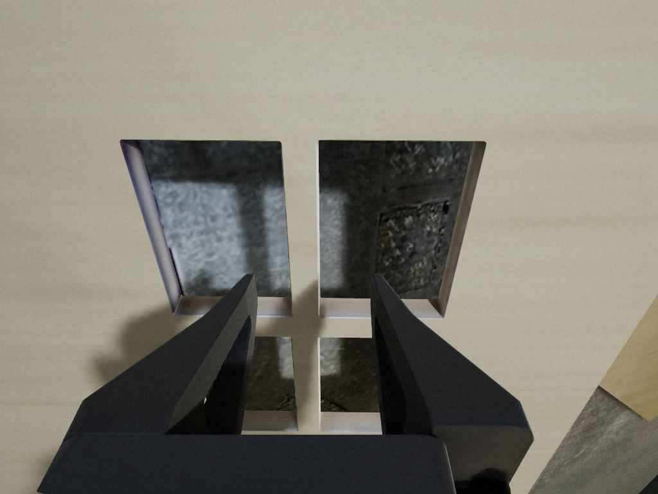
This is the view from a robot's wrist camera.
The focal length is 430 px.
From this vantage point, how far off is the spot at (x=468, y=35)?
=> 13.6 cm
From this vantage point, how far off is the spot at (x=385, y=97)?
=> 14.8 cm
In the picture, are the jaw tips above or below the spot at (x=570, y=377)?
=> above
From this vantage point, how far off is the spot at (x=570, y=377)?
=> 24.4 cm
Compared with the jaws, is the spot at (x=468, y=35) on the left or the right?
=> right
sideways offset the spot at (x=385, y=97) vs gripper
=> 2.5 cm right
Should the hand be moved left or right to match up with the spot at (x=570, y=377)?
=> right
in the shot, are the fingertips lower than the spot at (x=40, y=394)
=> no
